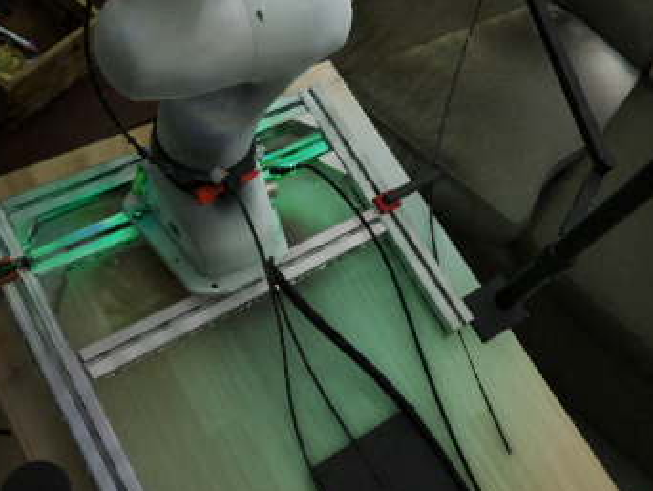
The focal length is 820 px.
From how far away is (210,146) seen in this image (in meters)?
0.893

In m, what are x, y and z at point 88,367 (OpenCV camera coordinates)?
(-0.265, 0.133, 0.982)

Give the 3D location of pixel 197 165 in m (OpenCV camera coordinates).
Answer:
(-0.142, -0.093, 0.931)

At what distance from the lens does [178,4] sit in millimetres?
707

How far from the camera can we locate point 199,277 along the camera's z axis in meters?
1.032

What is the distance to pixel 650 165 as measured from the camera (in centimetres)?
83.1

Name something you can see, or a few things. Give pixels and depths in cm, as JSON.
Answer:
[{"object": "wooden box", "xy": [31, 16], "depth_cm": 134.9}]

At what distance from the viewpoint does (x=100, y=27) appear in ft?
2.389

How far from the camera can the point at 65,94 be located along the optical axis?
132.3 cm

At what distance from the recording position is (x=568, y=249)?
3.260ft

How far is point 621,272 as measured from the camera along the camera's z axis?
1599 mm
